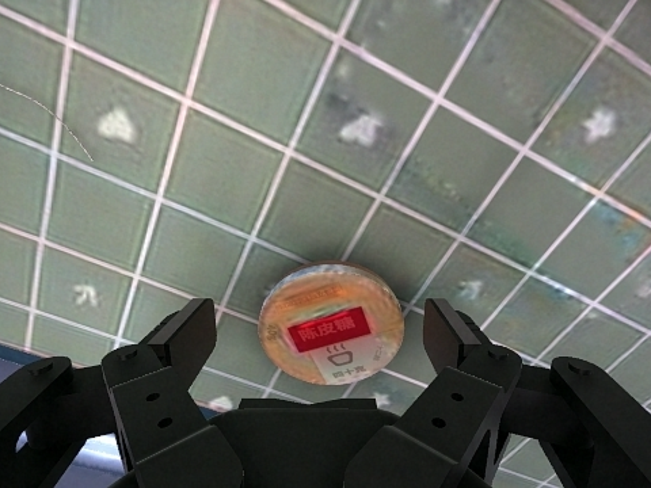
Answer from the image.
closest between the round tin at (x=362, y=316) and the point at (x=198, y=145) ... point at (x=198, y=145)
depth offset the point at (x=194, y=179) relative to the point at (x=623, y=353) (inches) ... -1.7
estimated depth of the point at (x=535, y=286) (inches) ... 7.4
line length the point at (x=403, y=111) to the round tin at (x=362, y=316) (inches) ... 4.1
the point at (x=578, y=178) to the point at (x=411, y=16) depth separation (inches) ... 1.1
